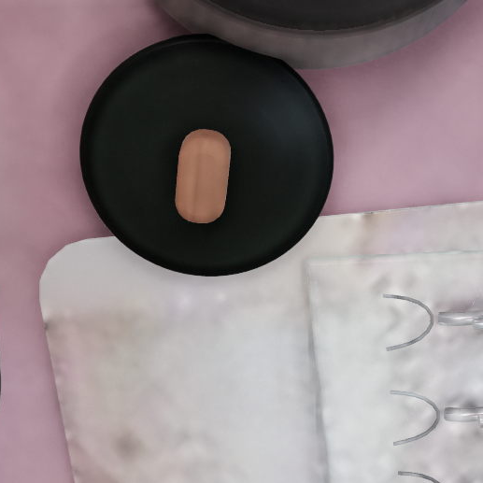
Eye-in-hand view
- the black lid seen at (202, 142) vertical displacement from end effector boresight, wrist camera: 0.5 in up.
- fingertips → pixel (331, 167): 3.3 in.
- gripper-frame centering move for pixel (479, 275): 2.0 in right, then 1.0 in down.
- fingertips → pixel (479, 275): 4.2 in.
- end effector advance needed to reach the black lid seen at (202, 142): 2.7 in.
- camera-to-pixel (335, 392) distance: 10.0 in.
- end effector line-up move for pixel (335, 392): 0.6 in right, then 2.2 in down.
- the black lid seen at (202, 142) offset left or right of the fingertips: 0.7 in left.
